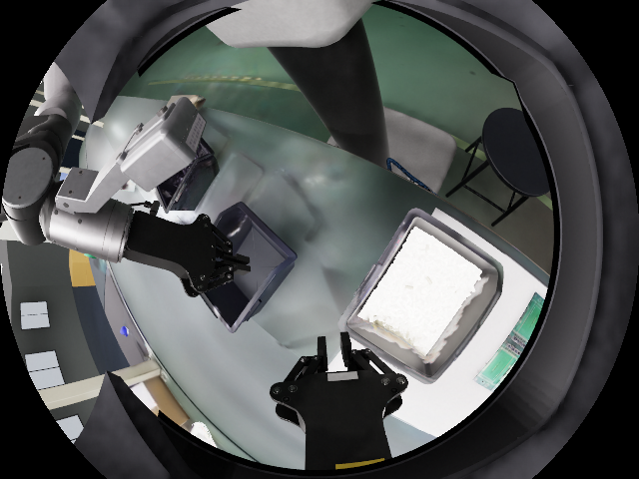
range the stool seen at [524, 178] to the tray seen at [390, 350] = 622 millimeters
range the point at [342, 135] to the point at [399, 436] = 570 millimeters
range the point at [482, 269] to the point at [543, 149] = 283 millimeters
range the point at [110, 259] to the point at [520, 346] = 500 millimeters
